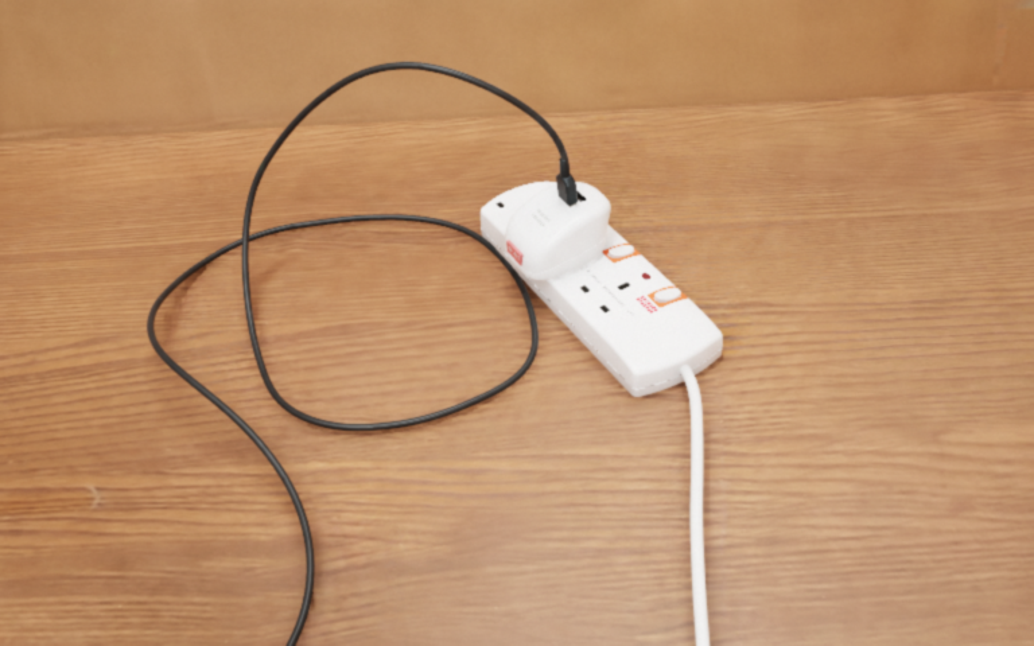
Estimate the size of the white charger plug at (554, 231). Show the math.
Physical size ≈ 7.5 cm
Endpoints: (507, 255), (609, 204)
Size in the image = √((609 − 507)² + (255 − 204)²) = 114 px
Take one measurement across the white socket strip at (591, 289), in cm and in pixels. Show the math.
Physical size ≈ 7.1 cm
Endpoints: (560, 320), (635, 249)
Size in the image = √((635 − 560)² + (320 − 249)²) = 103 px
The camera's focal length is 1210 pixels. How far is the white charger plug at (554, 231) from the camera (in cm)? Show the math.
Depth = focal length × physical size / size in the image = 1210 × 7.5 / 114 = 79.6 cm
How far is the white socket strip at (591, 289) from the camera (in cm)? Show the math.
Depth = focal length × physical size / size in the image = 1210 × 7.1 / 103 = 83.4 cm
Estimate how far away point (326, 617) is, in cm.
63.2
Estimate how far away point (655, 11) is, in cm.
93.0
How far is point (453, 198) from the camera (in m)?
0.89
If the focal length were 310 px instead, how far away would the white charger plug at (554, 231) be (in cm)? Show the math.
Depth = focal length × physical size / size in the image = 310 × 7.5 / 114 = 20.4 cm
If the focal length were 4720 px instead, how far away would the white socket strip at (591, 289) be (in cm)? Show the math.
Depth = focal length × physical size / size in the image = 4720 × 7.1 / 103 = 325.4 cm
